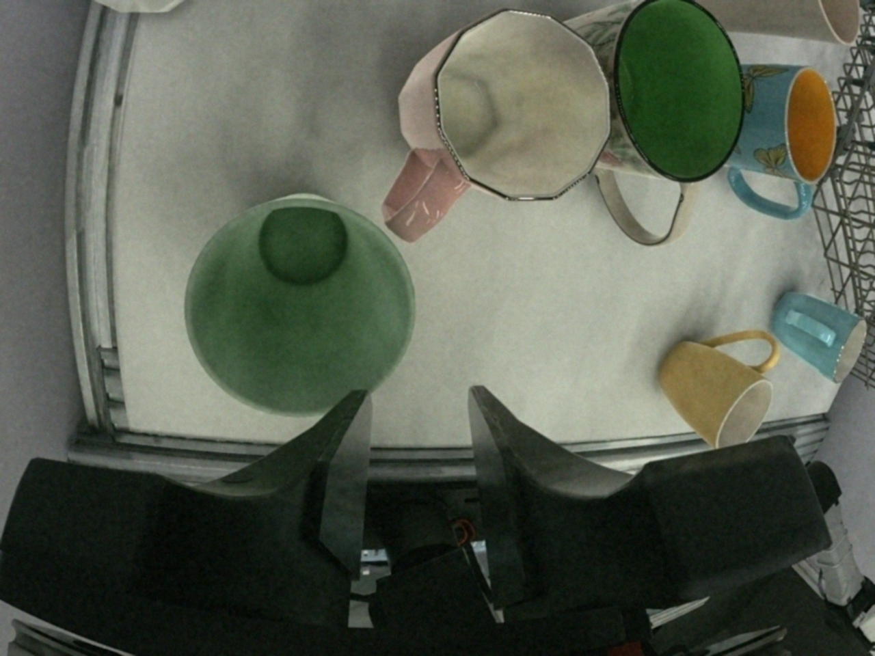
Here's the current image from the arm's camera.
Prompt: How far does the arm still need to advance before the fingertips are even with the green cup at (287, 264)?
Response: around 132 mm

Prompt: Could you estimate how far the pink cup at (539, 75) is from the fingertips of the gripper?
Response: around 174 mm

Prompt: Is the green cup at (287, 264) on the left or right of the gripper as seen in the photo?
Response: left

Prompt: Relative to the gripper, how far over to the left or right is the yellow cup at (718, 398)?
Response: 252 mm to the right

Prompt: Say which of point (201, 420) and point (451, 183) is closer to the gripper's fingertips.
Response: point (451, 183)

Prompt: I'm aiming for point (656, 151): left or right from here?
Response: right

